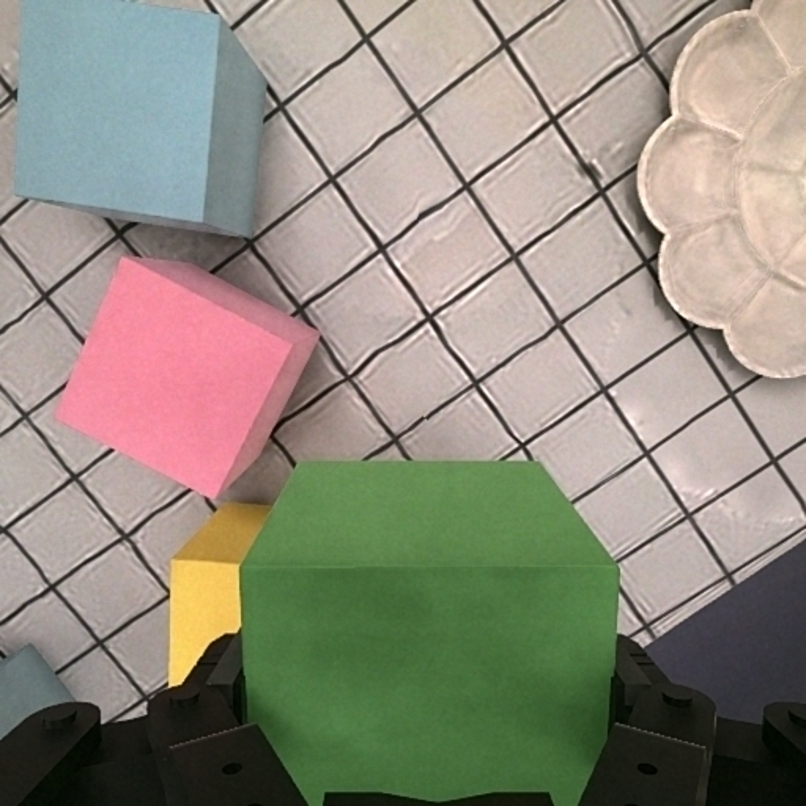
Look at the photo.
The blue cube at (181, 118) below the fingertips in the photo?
No.
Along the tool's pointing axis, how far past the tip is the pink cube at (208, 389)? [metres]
About 0.093m.
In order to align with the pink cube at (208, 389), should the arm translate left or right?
Looks like left.
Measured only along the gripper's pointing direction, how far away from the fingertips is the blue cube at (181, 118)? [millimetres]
83mm ahead.
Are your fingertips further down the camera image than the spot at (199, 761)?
No.
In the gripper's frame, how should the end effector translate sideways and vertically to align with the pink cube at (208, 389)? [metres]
Go 0.078m left and 0.058m up.
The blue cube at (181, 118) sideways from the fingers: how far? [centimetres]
It comes to 8.2cm left.
